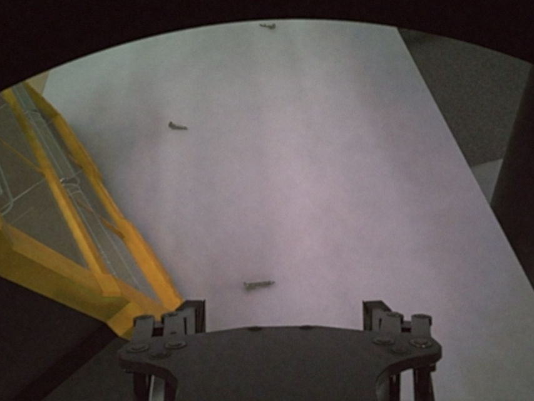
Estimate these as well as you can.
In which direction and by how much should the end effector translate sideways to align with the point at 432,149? Taken left-right from the claw, the point at 432,149 is located 12.9 cm right.
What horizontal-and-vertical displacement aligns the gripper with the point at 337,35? To face the point at 337,35 head-on, the hand should translate 5.9 cm right and 25.3 cm up.
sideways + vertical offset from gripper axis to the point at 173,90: The sideways and vertical offset from the gripper's axis to the point at 173,90 is 14.5 cm left and 19.4 cm up.
